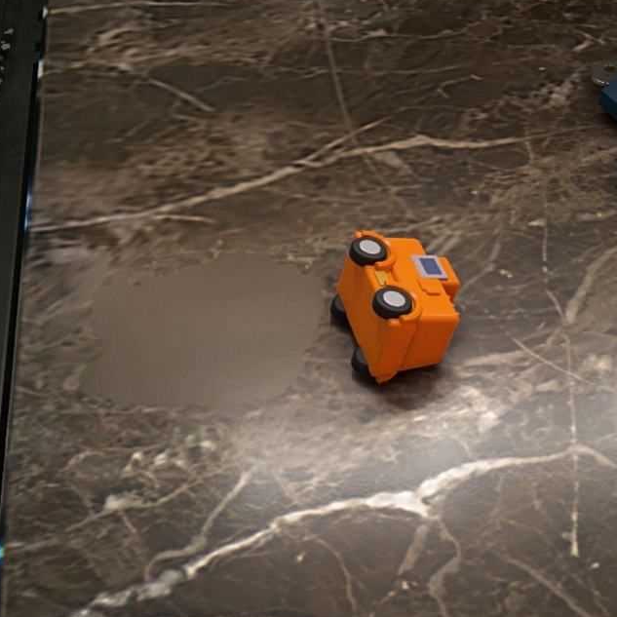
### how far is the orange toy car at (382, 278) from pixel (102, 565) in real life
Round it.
12 cm

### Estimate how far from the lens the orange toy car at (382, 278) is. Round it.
33 cm

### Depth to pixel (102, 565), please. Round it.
29 cm

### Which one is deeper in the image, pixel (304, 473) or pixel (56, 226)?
pixel (56, 226)

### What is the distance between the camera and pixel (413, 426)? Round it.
32 cm

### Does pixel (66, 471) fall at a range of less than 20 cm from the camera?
no

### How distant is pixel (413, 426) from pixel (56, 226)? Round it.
17 cm

